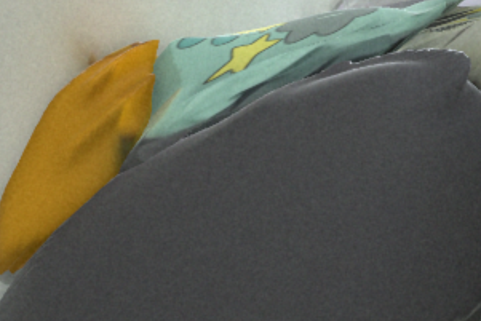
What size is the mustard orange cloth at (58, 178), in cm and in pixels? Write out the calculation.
True span ≈ 18.0 cm
Opposite edges: (0, 273), (142, 43)
Apparent span = √((142 − 0)² + (273 − 43)²) = 270 px
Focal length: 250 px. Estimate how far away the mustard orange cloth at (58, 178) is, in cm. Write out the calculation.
Depth = focal length × true span / apparent span = 250 × 18.0 / 270 = 16.7 cm
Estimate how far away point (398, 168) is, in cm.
8.6
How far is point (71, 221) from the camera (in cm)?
15.2
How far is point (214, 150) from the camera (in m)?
0.12
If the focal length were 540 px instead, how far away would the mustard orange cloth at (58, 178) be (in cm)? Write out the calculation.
Depth = focal length × true span / apparent span = 540 × 18.0 / 270 = 36.0 cm
